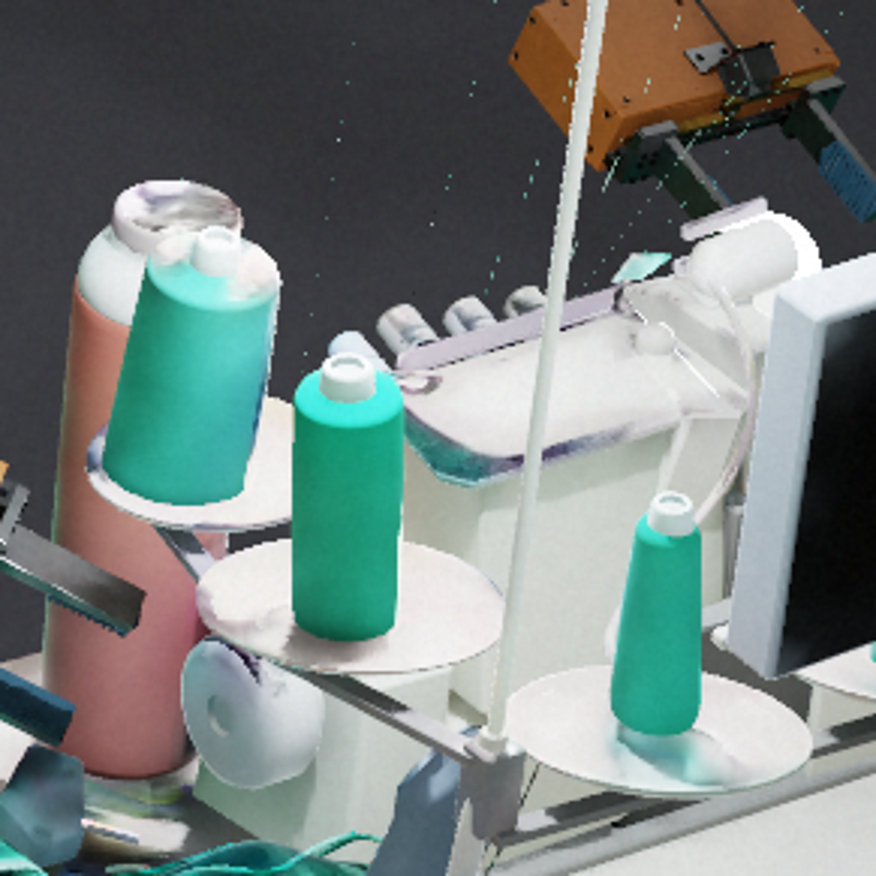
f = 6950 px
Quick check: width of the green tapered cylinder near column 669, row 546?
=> 0.03 m.
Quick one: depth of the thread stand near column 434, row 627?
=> 2.98 m.
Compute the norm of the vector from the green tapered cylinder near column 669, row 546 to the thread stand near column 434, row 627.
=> 0.13 m.
